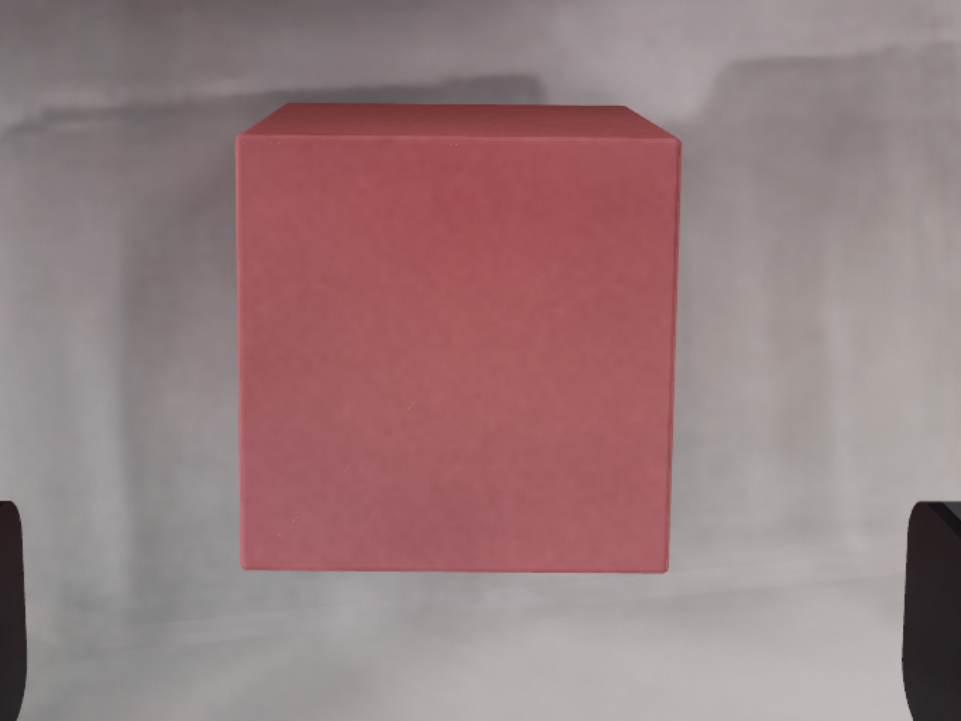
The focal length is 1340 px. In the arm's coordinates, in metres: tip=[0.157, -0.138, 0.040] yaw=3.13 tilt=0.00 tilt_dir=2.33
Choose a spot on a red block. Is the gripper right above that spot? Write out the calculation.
Red block: pixel (428, 260)
Where the gripper would land: (457, 353)
Gap right in the picture ≈ -0.004 m
Gap up in the picture ≈ 0.015 m
Picture right, in the arm's axes = (cos(yaw), sin(yaw)) = (cos(3.13), sin(3.13)) = (-1.000, 0.012)
Picture up, in the arm's axes = (-sin(yaw), cos(yaw)) = (-0.012, -1.000)
Move = gap right × picture right + gap up × picture up = -0.004 × (-1.000, 0.012) + 0.015 × (-0.012, -1.000) = (0.004, -0.015) m
Goal = tip + move = (0.157, -0.138) + (0.004, -0.015) = (0.161, -0.153) m
Length of the move = √(0.004² + (-0.015)²) = 0.016 m
Lined up (within 0.02 m)? 0.016 < 0.02, so yes
